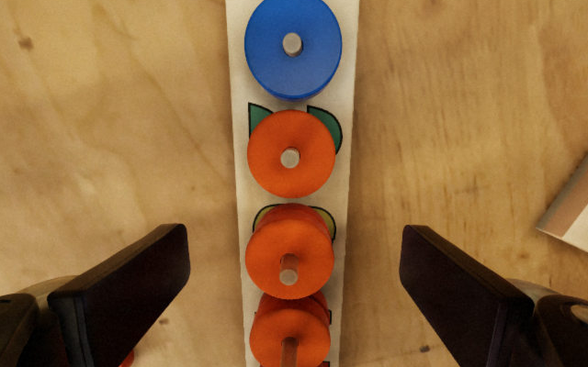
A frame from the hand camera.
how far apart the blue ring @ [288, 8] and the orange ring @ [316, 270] 9.9 cm
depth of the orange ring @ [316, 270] 8.9 cm
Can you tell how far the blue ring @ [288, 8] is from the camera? 7.9 cm
